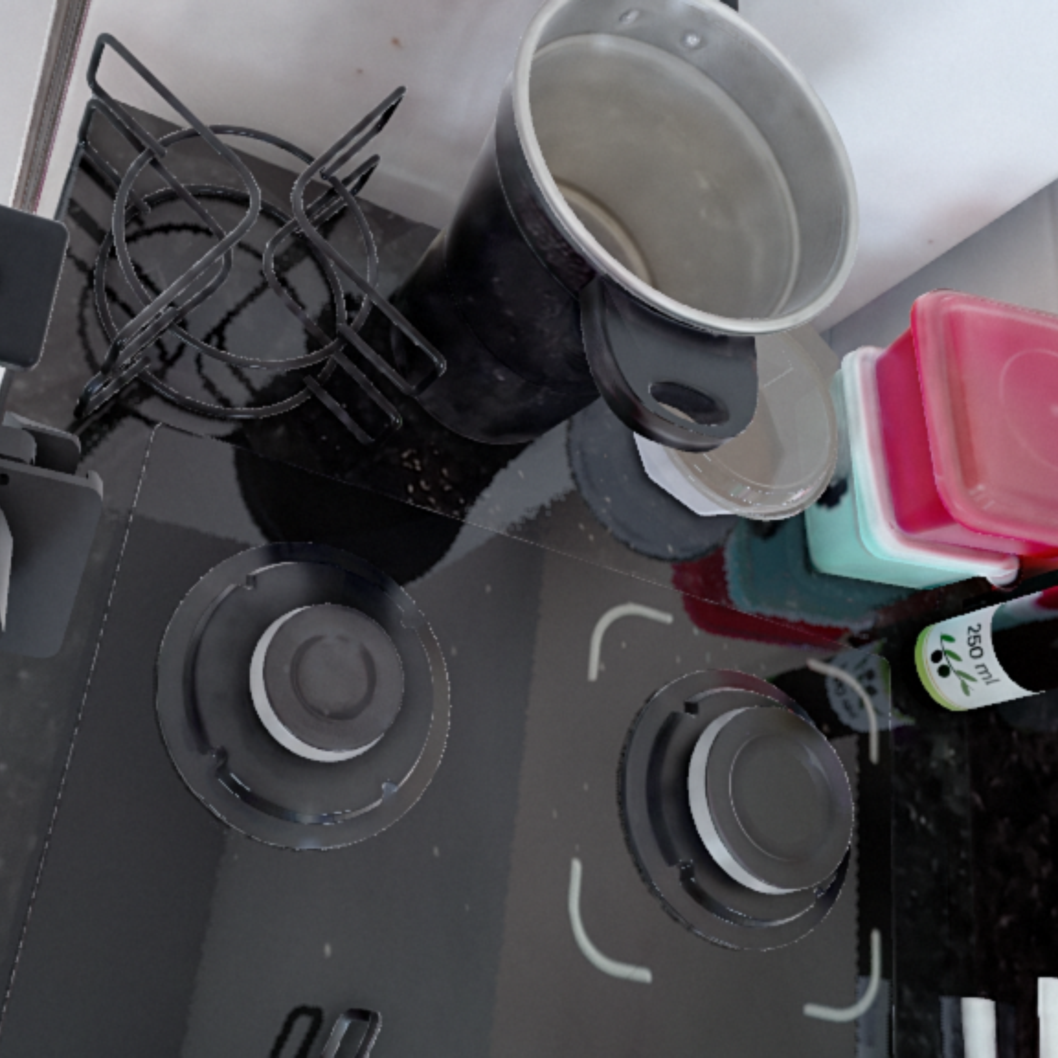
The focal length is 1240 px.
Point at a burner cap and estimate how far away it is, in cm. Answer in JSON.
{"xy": [787, 776], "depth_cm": 62.7}
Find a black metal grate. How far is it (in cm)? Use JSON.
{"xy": [114, 360], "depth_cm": 52.2}
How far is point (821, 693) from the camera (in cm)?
69.6
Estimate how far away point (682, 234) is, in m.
0.624
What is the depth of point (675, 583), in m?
0.687
